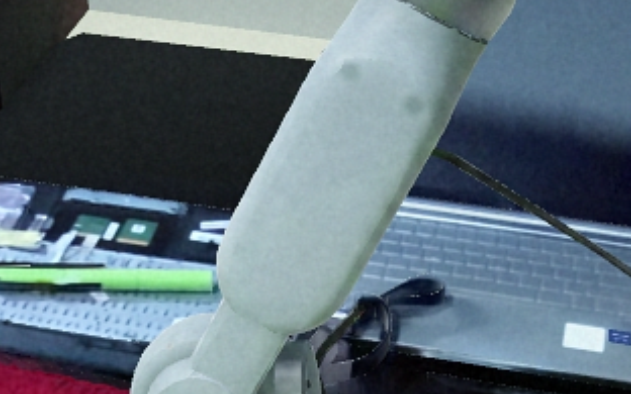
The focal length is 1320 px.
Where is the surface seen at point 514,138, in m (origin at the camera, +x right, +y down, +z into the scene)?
(0.179, -0.052, 1.203)

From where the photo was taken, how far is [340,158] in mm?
664

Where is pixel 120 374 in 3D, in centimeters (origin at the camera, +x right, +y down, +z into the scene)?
(-15.7, 14.3, 104.6)

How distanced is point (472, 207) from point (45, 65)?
1.798 ft

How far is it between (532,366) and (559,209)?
208mm

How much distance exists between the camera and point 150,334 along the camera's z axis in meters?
1.097

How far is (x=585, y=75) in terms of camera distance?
1.187 meters

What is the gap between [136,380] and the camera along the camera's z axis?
724 millimetres

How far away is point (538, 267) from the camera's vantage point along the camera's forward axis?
45.20 inches

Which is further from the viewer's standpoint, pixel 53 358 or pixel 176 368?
pixel 53 358

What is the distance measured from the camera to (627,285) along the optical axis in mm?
1127

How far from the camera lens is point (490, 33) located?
679 millimetres

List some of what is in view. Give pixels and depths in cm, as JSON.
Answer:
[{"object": "black panel", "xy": [148, 100], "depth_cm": 142.6}, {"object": "green black cylinder", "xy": [27, 275], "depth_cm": 113.2}]

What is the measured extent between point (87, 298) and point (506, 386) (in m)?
0.365

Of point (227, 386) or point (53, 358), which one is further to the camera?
point (53, 358)

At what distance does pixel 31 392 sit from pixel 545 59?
53.6 centimetres

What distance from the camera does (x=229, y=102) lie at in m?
1.427
